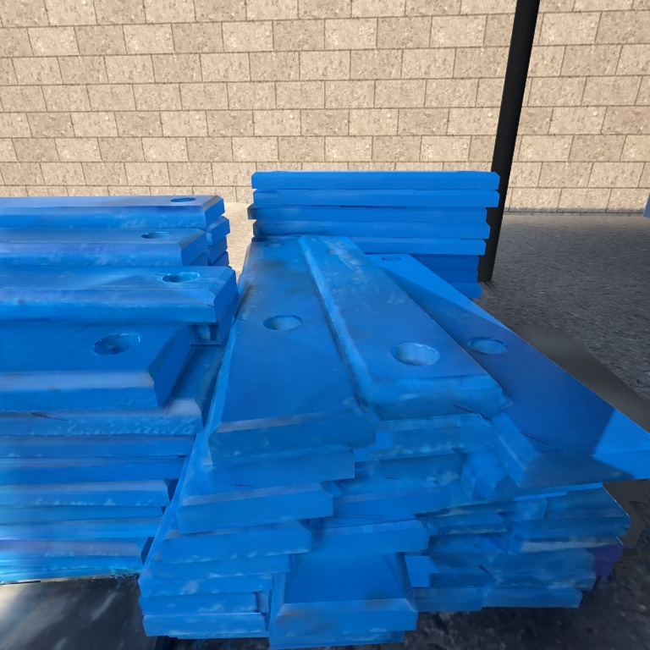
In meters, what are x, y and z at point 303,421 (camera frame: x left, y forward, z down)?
(0.014, 0.259, 0.064)

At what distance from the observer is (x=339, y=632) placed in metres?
0.306

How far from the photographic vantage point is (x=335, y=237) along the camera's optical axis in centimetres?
81.0

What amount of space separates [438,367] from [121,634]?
16.53 inches

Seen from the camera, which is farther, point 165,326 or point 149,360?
point 165,326

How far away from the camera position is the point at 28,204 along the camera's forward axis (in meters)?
0.616

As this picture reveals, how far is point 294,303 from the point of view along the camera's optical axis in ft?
1.498

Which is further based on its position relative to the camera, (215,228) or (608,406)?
(215,228)

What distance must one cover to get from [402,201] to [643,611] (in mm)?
693

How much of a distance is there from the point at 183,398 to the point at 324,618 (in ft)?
0.682

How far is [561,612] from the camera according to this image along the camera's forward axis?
44.0cm

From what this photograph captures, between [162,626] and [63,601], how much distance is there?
15.9 cm

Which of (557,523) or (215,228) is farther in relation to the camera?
(215,228)

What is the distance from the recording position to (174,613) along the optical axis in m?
0.348

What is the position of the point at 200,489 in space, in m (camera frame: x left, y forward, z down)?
(0.088, 0.275, 0.116)

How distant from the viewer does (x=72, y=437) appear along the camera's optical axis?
35.7 centimetres

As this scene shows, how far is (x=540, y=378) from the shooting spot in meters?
0.359
